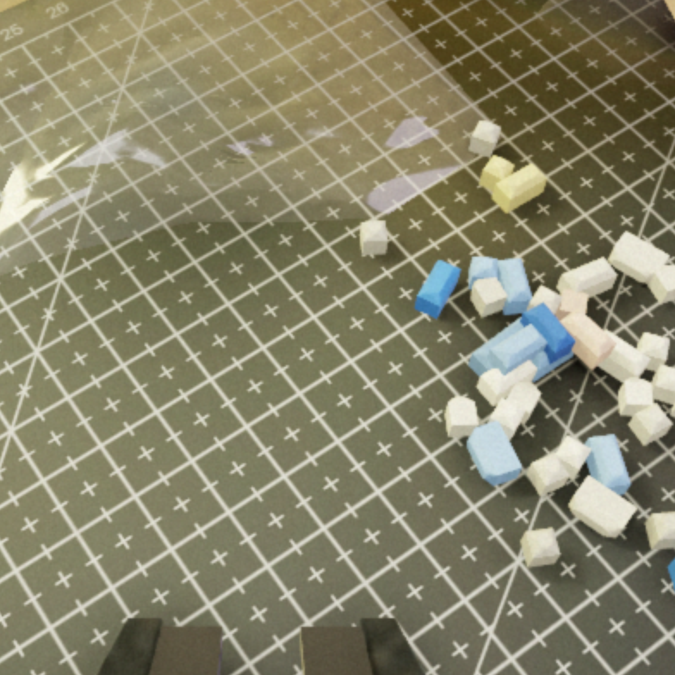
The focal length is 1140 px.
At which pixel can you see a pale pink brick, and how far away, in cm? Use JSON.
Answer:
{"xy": [589, 353], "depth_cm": 17.6}

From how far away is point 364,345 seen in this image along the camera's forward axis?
183 millimetres

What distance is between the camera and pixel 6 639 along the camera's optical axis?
0.156m

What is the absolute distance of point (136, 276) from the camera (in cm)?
18.7

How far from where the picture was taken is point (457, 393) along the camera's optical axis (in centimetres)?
18.0

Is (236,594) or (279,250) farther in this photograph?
(279,250)

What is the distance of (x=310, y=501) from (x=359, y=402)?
0.018 meters

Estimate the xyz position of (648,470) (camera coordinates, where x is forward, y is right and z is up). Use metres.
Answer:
(0.175, 0.046, -0.020)

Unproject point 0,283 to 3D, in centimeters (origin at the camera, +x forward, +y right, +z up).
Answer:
(18.5, -5.6, 0.9)

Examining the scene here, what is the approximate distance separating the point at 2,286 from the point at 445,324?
0.238 ft

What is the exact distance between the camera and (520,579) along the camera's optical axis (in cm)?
16.5

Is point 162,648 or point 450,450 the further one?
point 450,450

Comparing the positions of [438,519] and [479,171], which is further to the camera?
[479,171]

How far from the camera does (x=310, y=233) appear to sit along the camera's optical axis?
0.193 metres

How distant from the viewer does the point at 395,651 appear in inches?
5.17

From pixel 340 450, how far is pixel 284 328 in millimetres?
23

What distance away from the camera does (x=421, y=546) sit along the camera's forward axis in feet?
0.547

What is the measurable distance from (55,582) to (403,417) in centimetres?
5.7
